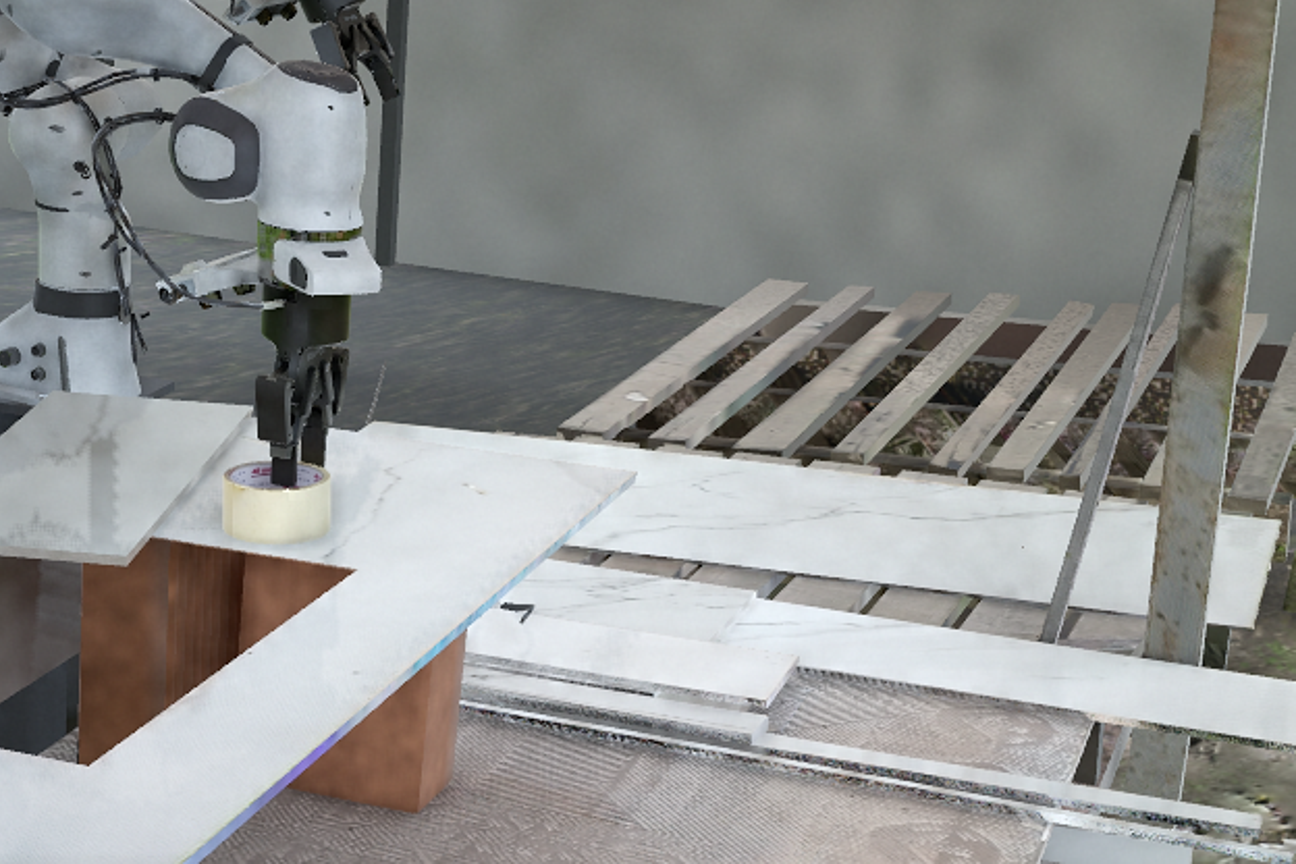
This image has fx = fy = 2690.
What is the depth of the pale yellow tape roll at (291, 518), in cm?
226.7
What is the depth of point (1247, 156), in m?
2.741
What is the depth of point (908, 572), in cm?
319.5
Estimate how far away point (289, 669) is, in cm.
197.5
